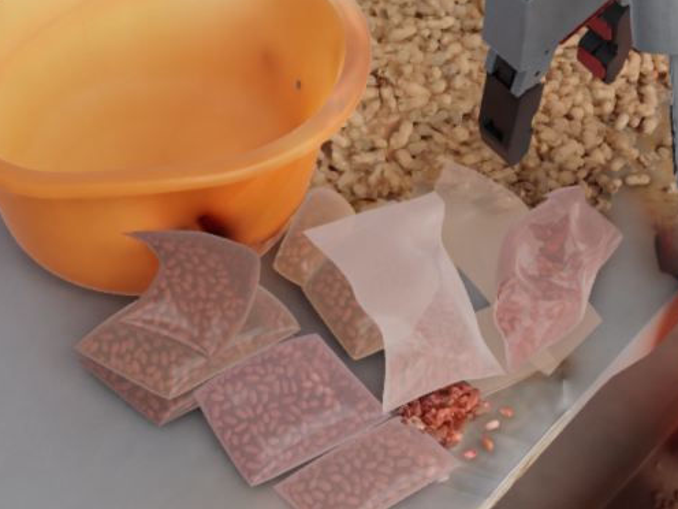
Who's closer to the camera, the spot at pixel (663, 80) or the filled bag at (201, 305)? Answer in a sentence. I'd say the filled bag at (201, 305).
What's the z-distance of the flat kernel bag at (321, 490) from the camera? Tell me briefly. Roughly 1.40 m from the viewpoint.
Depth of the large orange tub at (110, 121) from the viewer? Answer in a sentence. It's 1.78 m away.
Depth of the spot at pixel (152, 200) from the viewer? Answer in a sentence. That's 1.44 m.
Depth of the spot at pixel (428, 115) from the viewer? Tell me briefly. Close to 1.71 m.
